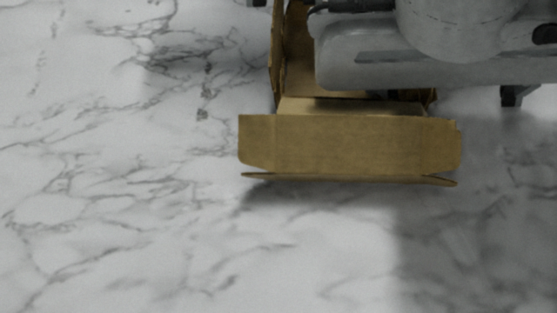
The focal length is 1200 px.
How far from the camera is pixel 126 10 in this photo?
101.2 cm

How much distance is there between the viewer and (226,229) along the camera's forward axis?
83.4cm

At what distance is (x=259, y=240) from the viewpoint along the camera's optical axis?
0.826 meters

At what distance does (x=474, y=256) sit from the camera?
813mm

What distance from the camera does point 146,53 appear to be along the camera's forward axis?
3.187ft

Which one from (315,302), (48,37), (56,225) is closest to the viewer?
(315,302)

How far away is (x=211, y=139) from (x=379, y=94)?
13.1 cm

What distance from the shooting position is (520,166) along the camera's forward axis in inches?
34.38

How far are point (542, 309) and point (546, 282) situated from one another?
0.077 feet

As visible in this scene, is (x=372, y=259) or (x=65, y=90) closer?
(x=372, y=259)

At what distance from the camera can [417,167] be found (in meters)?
0.830

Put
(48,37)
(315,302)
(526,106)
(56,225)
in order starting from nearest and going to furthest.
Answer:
1. (315,302)
2. (56,225)
3. (526,106)
4. (48,37)

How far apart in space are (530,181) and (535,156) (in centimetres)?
2.6

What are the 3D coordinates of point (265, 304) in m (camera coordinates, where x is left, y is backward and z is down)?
(0.008, -0.786, 0.097)

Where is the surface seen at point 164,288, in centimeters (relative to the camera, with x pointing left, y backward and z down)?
(7.6, -79.7, 8.8)

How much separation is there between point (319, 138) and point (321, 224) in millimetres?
60

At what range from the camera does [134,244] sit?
0.825m

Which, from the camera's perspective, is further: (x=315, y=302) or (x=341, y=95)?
(x=341, y=95)

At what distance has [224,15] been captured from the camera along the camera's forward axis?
3.299 ft

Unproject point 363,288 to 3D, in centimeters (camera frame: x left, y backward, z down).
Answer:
(-5.6, -79.5, 8.8)

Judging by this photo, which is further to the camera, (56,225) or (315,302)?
(56,225)

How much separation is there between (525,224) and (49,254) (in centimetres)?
33.0

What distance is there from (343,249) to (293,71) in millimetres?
183
